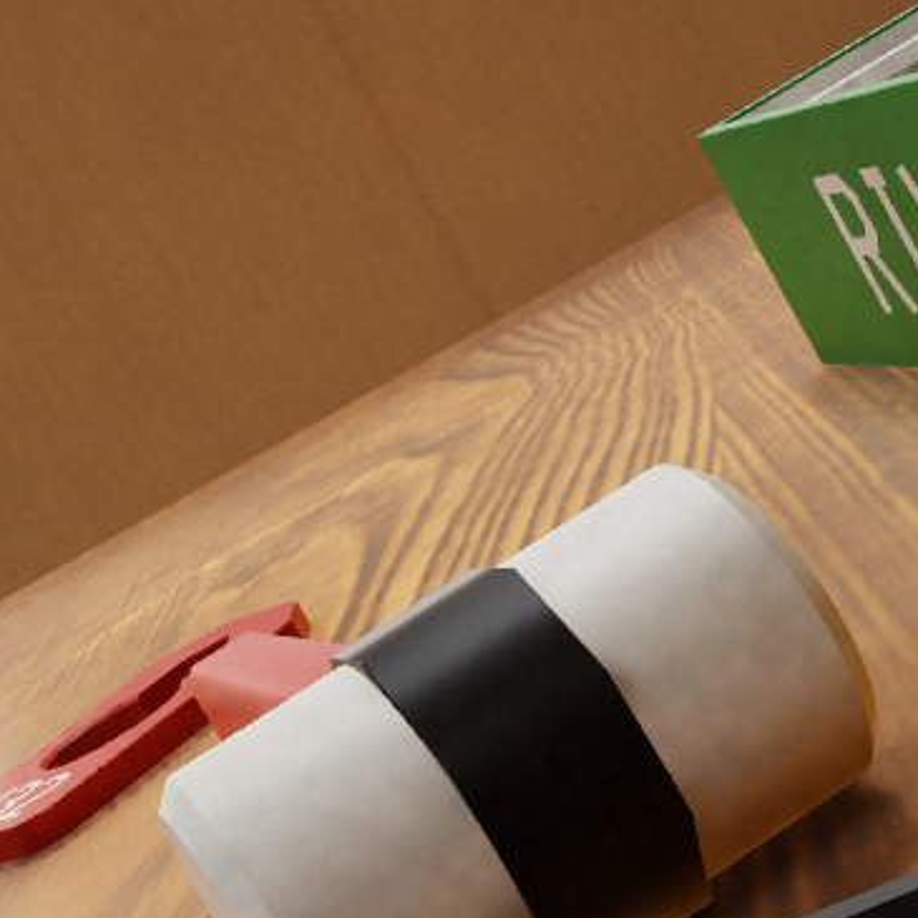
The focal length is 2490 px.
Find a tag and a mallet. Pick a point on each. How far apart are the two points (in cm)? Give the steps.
Tag: pixel (84, 785), depth: about 49.6 cm
Mallet: pixel (496, 803), depth: about 25.6 cm
Gap across the image: about 7.1 cm
Depth gap = 49.6 - 25.6 = 24.0 cm
Straight-line distance = sqrt(gap across the image^2 + depth gap^2) = sqrt(7.1^2 + 24.0^2) = 25.0 cm
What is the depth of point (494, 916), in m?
0.257
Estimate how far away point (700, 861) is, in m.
0.266
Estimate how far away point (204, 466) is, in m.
0.934
